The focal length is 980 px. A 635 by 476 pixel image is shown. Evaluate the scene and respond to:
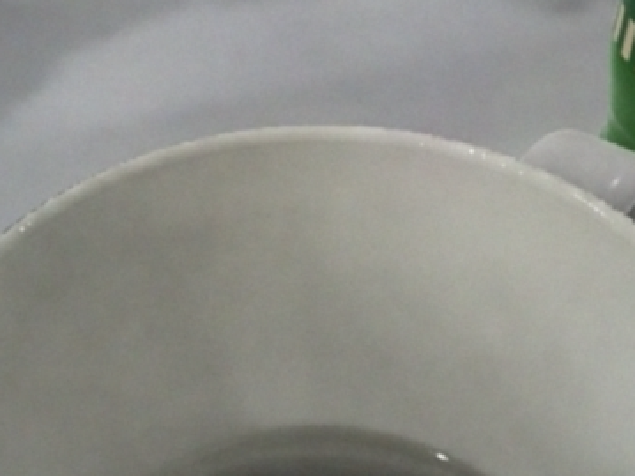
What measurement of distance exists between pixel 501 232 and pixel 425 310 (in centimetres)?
2.1

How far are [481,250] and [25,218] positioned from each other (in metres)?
0.056

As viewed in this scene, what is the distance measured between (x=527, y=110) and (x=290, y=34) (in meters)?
0.112

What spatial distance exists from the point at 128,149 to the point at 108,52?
0.219 ft

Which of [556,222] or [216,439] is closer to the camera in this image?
[556,222]

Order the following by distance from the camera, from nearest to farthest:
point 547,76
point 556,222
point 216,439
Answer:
1. point 556,222
2. point 216,439
3. point 547,76

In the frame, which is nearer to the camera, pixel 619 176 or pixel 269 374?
pixel 619 176

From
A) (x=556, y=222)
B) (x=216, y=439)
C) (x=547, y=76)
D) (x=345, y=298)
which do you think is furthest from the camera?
(x=547, y=76)

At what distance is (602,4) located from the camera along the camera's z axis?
1.469 ft

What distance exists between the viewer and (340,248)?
0.435 ft

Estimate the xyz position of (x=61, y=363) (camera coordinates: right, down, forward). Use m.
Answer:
(-0.032, 0.016, 0.123)

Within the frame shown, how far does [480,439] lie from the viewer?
152 mm

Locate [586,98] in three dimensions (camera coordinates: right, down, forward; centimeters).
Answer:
(10.9, -5.6, 40.4)

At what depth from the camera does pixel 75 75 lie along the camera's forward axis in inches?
16.74

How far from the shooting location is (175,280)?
0.426 ft

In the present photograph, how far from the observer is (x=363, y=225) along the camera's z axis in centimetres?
12.9

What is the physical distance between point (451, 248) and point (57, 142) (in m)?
0.297

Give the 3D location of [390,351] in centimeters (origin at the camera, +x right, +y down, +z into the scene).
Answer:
(1.1, 1.7, 14.7)

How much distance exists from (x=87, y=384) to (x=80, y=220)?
29mm

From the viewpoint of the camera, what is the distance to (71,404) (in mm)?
129

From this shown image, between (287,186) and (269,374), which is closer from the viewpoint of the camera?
(287,186)

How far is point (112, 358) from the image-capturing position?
0.132 meters

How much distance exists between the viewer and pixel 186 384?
0.147 m
